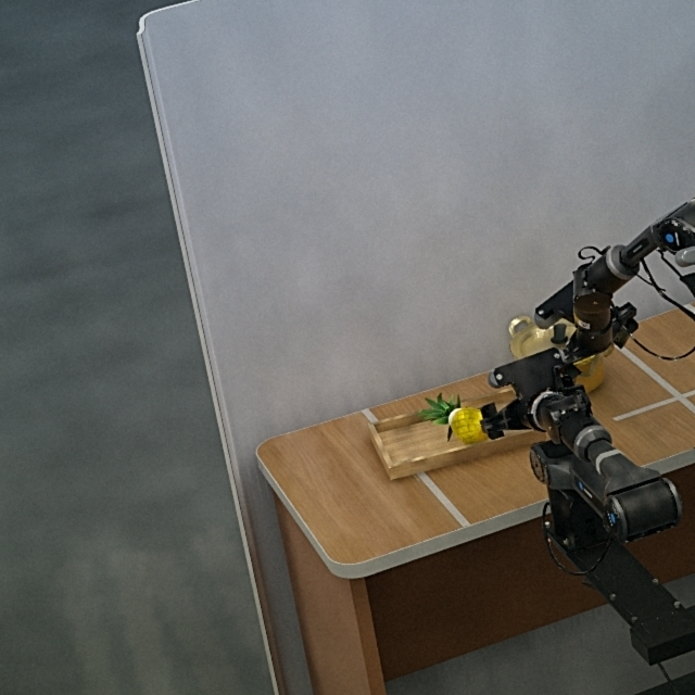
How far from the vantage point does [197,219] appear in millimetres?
4285

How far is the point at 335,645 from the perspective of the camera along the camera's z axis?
4386 millimetres

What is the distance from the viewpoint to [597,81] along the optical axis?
442.9 centimetres

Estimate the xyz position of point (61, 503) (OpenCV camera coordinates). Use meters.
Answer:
(-0.625, 0.340, 5.915)

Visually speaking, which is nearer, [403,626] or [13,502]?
[403,626]

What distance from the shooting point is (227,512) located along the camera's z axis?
5767 millimetres

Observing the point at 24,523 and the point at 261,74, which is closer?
the point at 261,74

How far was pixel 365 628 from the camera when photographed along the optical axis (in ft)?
13.755

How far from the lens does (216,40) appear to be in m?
4.175

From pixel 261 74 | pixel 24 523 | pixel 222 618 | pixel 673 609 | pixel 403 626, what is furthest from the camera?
pixel 24 523

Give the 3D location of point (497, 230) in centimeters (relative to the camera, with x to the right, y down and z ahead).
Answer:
(24.8, -19.3, 446.8)

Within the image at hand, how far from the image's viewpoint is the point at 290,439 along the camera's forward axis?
175.96 inches

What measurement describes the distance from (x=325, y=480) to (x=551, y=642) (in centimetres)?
71.6

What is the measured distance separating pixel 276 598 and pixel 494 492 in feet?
1.867

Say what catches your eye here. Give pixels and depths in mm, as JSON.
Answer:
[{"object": "yellow pineapple", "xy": [468, 430], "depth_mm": 4300}]

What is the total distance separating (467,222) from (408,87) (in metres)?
0.266

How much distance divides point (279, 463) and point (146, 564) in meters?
1.292

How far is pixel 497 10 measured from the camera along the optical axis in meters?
4.311
